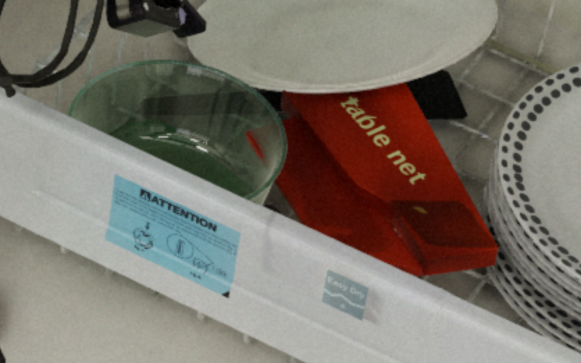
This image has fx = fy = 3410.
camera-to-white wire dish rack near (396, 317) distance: 2.15 m
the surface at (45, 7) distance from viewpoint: 2.49 m
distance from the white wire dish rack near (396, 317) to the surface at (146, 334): 0.20 m
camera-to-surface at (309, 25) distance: 2.48 m
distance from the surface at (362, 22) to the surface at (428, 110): 0.08 m
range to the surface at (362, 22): 2.48 m
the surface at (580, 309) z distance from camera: 2.27 m
